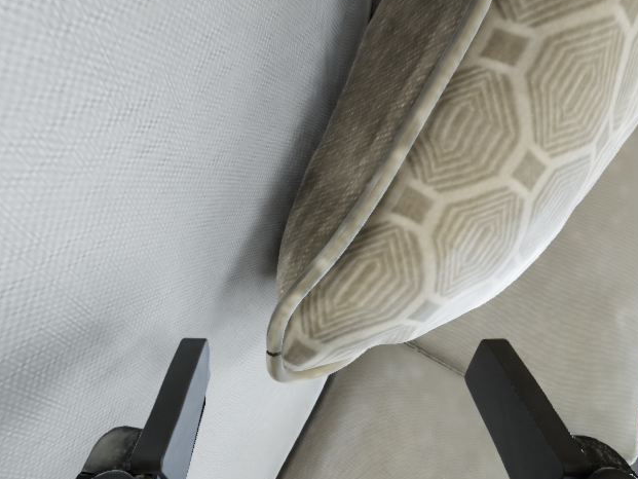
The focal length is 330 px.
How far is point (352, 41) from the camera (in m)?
0.166
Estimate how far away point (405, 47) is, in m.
0.135
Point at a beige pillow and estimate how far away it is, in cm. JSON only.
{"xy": [605, 25], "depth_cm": 11.0}
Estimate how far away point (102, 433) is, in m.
0.103
